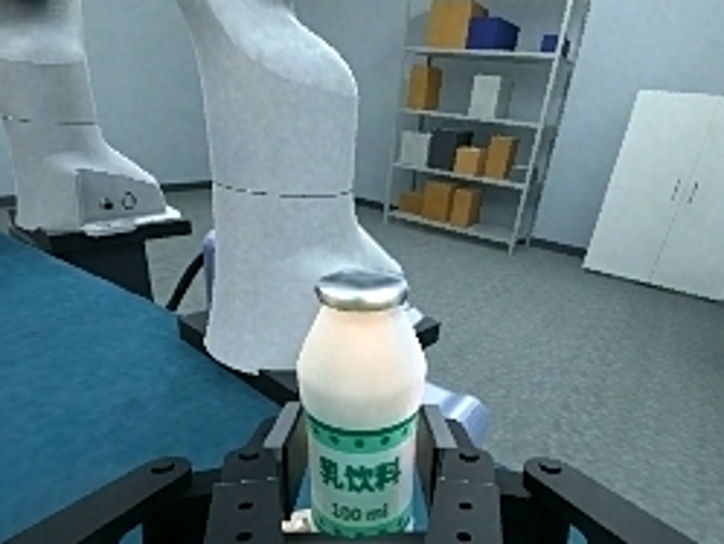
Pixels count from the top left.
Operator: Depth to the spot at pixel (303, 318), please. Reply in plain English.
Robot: Around 0.355 meters.
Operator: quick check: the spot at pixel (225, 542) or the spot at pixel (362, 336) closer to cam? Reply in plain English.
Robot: The spot at pixel (225, 542) is closest.
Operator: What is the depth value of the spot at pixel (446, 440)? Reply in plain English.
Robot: Maybe 0.114 meters.
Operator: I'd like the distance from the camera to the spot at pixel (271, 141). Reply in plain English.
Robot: The camera is 0.323 meters from the spot at pixel (271, 141).
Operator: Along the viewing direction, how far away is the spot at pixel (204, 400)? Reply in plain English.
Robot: About 0.350 meters.
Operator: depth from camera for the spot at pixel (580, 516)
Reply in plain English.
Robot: 0.079 meters or so.
